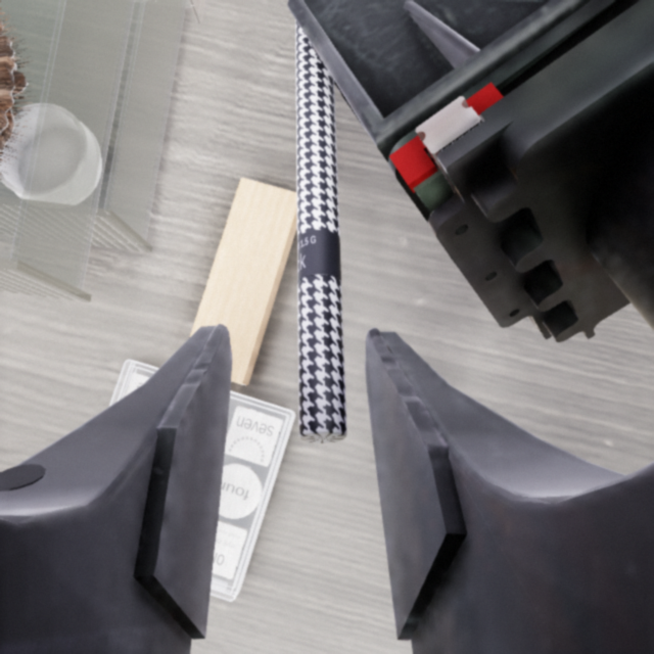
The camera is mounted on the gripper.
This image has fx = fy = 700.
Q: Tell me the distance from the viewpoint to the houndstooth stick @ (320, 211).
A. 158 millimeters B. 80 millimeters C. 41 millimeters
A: A
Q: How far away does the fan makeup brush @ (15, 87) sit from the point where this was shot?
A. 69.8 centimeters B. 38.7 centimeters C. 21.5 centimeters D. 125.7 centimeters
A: C
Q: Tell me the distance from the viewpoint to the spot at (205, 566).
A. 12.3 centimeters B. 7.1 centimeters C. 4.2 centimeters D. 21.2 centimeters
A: A
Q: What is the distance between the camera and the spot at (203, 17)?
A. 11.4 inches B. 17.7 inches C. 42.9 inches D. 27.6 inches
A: A
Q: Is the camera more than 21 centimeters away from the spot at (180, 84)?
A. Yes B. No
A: A
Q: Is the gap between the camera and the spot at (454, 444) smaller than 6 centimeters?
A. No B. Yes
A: A
